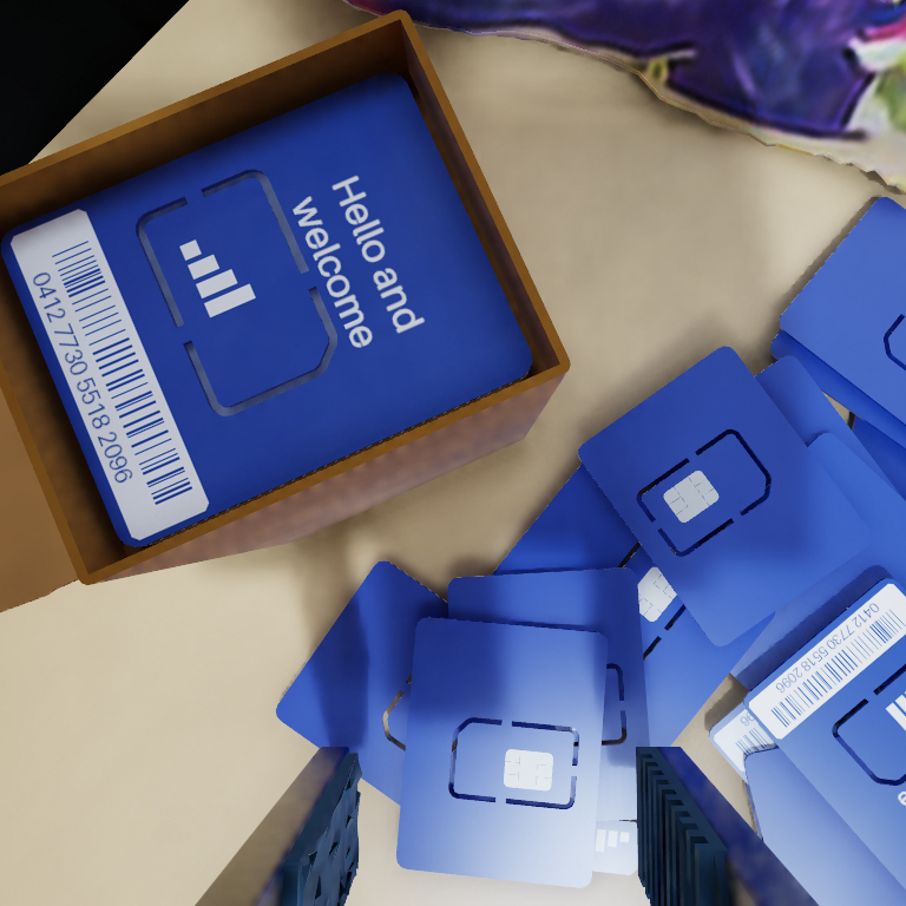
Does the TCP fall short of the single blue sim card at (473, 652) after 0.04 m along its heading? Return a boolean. False
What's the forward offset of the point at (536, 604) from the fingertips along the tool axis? Approx. 0.021 m.
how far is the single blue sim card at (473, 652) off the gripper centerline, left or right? Left 0.006 m.
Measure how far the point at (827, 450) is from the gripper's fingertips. Approx. 0.105 m.
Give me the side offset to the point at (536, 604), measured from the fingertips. Right 0.008 m.
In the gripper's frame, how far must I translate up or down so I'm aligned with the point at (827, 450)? Up 0.072 m.
